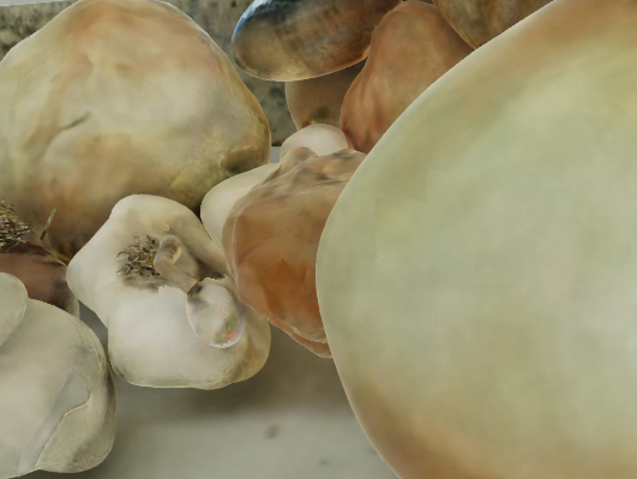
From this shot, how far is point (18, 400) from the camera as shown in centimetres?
16.0

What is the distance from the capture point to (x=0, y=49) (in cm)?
44.7

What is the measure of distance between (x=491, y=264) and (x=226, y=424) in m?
0.116

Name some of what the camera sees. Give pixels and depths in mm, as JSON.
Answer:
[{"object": "garlic bulb", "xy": [185, 321], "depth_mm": 195}]

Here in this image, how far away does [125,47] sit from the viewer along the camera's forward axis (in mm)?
228

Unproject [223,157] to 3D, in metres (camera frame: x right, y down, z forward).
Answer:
(-0.029, -0.025, 0.244)

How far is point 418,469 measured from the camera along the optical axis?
0.395 feet

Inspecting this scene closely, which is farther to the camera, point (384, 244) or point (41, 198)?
point (41, 198)

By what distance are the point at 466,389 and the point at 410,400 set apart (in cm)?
1.2

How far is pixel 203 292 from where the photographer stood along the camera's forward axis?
0.184 metres

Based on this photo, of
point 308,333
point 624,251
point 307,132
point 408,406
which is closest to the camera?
point 624,251

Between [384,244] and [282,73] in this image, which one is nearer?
[384,244]

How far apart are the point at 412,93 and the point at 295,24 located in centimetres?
4.7

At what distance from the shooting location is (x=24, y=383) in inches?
6.37

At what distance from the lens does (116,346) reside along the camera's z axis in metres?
0.191

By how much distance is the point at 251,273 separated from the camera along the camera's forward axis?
17.7 cm

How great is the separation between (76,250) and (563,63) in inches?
6.29

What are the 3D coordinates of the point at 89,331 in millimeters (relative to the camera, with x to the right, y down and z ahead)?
(-51, 20, 179)
